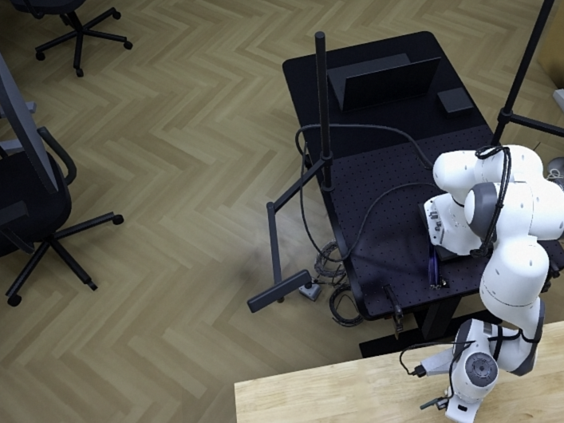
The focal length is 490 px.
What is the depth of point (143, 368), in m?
2.163
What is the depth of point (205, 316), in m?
2.279
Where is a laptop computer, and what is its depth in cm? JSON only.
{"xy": [404, 74], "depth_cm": 178.7}
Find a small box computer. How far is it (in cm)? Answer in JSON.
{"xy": [455, 108], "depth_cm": 186.9}
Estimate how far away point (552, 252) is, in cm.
155.4
